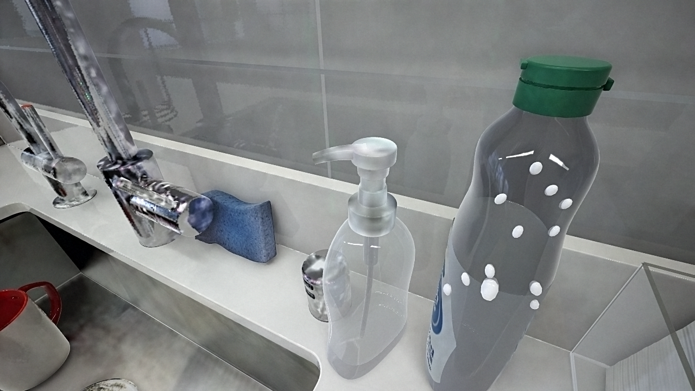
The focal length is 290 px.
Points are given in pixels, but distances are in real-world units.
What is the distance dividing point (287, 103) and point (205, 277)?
0.208 metres

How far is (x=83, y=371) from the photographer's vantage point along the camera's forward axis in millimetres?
400

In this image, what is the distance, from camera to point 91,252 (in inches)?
16.73

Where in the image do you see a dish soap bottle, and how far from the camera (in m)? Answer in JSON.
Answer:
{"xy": [550, 169], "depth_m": 0.109}

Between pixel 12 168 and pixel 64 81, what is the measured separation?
28.8 centimetres

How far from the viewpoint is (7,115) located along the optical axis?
1.202 feet

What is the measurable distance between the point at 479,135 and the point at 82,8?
433 millimetres

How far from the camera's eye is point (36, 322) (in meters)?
0.370

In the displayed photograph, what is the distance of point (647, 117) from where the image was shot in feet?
0.506

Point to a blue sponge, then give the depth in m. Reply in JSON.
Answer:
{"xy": [236, 234], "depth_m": 0.329}

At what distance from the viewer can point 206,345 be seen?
406mm

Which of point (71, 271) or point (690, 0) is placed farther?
point (71, 271)

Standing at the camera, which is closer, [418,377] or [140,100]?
[418,377]

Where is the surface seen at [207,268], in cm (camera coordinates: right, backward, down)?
(-15.9, -32.5, 8.3)

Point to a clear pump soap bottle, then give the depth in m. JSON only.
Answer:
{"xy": [355, 297], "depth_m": 0.170}

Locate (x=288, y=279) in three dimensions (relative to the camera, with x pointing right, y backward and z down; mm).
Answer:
(-64, -308, 91)

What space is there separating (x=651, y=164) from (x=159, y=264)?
17.25 inches

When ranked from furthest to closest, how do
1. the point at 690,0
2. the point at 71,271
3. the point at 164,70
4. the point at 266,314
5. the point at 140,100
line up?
the point at 71,271, the point at 140,100, the point at 164,70, the point at 266,314, the point at 690,0

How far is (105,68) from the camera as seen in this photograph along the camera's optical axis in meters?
0.353

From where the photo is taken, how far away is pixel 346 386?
221 millimetres

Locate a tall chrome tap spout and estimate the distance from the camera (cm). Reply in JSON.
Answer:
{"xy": [56, 30], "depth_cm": 23.5}
